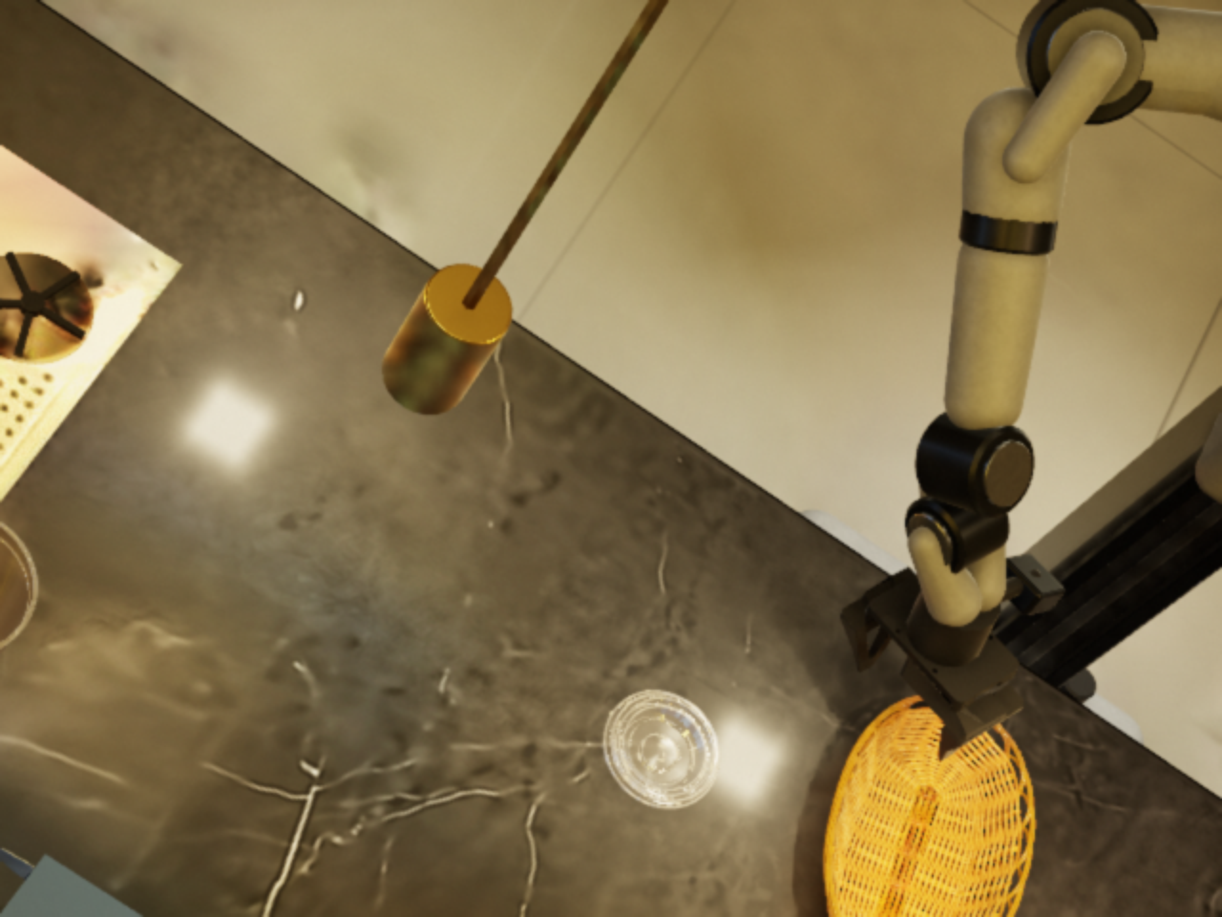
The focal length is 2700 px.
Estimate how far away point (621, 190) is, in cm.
329.1
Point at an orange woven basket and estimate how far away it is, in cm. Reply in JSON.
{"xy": [850, 810], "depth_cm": 201.2}
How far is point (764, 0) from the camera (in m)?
3.503
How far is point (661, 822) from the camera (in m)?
1.973
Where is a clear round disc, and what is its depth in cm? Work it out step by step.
Pixel: (674, 728)
Edge pixels: (614, 722), (715, 772)
Apparent span = √((715 − 614)² + (772 − 722)²) = 113 px
Physical span ≈ 8.4 cm
Depth = focal length × physical span ÷ apparent span = 2700 × 8.4 ÷ 113 = 200.7 cm
